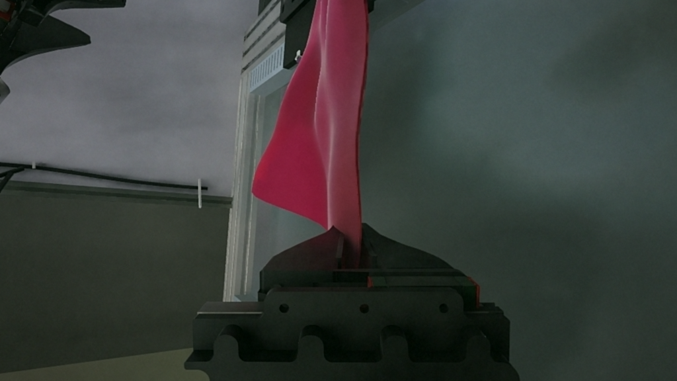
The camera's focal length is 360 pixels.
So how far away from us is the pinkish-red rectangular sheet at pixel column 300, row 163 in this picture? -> 283 millimetres
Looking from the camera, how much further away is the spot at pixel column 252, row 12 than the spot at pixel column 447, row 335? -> 584 millimetres
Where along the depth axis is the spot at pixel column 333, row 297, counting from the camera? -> 90 millimetres
